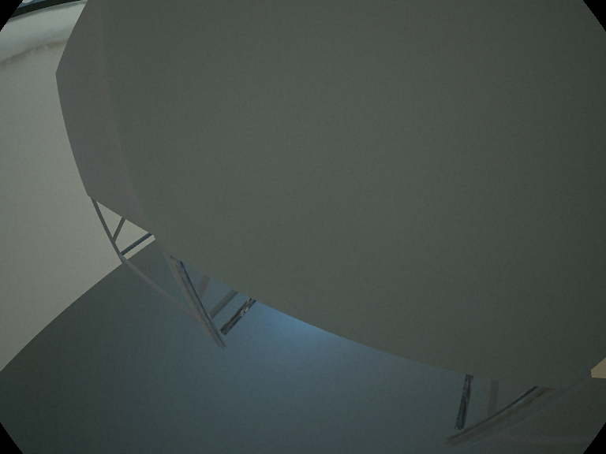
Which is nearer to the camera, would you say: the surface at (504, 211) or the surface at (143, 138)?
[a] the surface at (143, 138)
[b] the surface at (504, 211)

b

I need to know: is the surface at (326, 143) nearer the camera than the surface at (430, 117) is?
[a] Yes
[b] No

b

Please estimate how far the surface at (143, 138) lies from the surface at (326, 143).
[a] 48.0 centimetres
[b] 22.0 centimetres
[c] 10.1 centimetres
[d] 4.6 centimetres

a

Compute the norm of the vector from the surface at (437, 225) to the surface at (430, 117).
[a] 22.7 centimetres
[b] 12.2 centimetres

b

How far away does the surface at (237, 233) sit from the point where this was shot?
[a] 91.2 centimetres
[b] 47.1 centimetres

b

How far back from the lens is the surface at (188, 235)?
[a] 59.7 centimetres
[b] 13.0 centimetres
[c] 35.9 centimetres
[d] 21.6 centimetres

a

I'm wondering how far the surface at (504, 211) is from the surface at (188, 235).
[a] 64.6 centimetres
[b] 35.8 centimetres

a

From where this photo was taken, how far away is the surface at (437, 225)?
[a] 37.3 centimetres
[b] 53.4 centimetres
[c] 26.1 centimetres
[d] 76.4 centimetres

c

